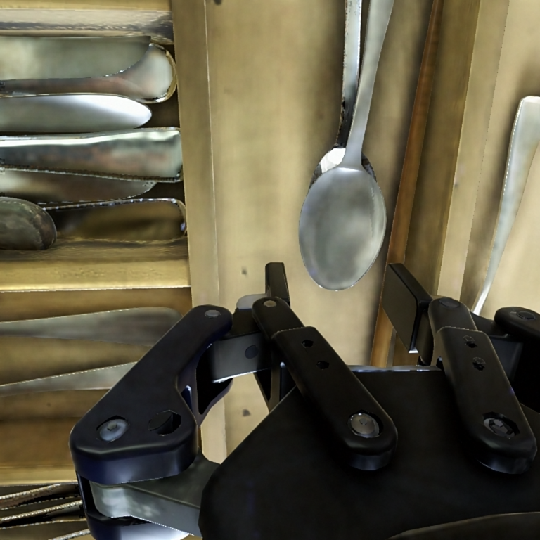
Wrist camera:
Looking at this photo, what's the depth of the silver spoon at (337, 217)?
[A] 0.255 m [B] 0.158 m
B
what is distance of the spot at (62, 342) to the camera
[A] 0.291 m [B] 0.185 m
B
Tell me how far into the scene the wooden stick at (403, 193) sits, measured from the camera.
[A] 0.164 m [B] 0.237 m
A
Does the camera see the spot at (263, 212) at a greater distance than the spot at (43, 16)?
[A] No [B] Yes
B
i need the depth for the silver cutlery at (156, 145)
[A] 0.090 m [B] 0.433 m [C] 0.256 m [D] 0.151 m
D
